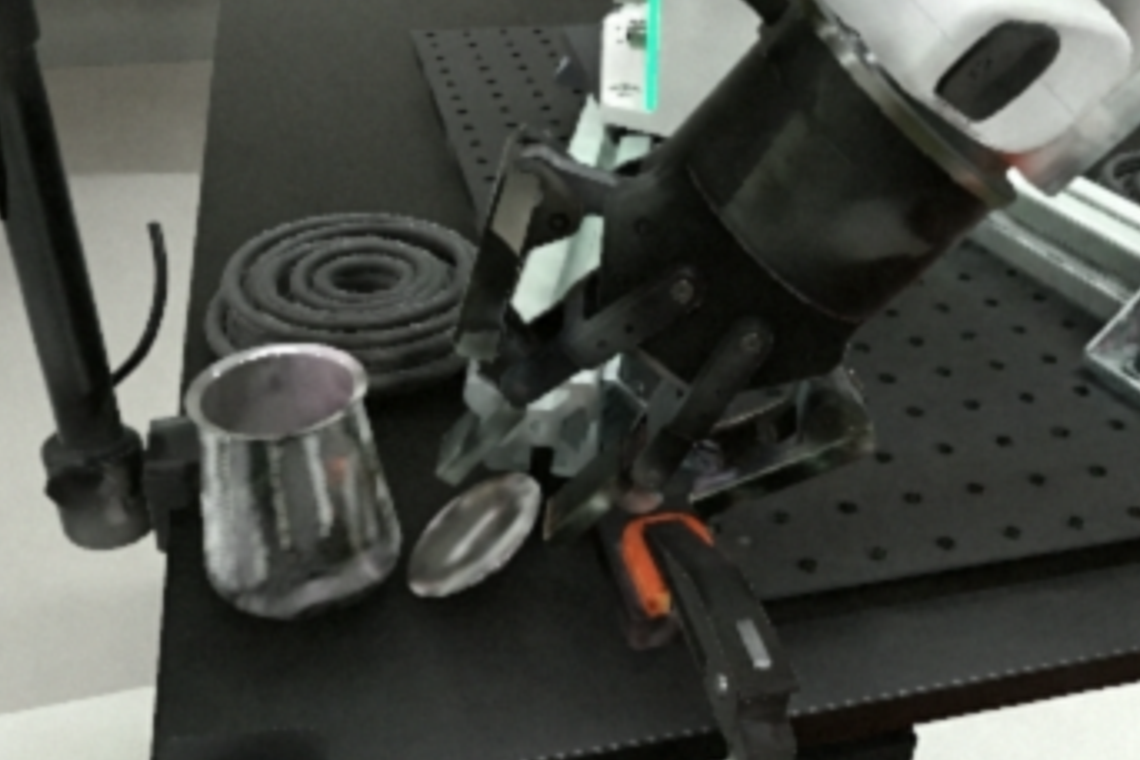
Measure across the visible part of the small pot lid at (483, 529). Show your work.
True span: about 5.3 cm
Edge pixels: (410, 588), (537, 486)
Apparent span = sqrt((537 - 410)^2 + (588 - 486)^2) = 163 px
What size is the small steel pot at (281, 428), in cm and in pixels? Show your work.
True span: about 8.7 cm
Edge pixels: (262, 346), (316, 616)
Apparent span = sqrt((316 - 262)^2 + (616 - 346)^2) = 275 px
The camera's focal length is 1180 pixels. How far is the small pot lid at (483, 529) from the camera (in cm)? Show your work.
Distance from the camera = focal length * true span / apparent span = 1180 * 5.3 / 163 = 38.4 cm
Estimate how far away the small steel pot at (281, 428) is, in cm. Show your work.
Distance from the camera = focal length * true span / apparent span = 1180 * 8.7 / 275 = 37.3 cm
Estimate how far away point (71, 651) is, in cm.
138.0
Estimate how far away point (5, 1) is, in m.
0.319
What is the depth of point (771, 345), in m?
0.335
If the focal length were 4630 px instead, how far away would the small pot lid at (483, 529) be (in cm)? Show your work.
Distance from the camera = focal length * true span / apparent span = 4630 * 5.3 / 163 = 150.5 cm
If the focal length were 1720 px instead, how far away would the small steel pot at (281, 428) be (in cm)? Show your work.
Distance from the camera = focal length * true span / apparent span = 1720 * 8.7 / 275 = 54.4 cm
